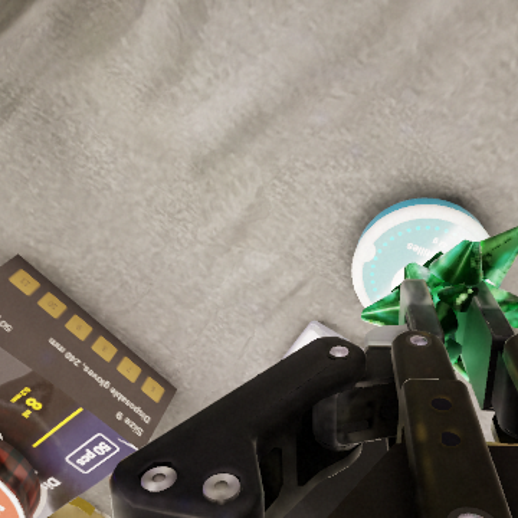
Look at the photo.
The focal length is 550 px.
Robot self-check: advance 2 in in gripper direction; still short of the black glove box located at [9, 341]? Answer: yes
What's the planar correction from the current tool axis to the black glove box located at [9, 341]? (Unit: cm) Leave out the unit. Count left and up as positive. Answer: 20.9, -6.9
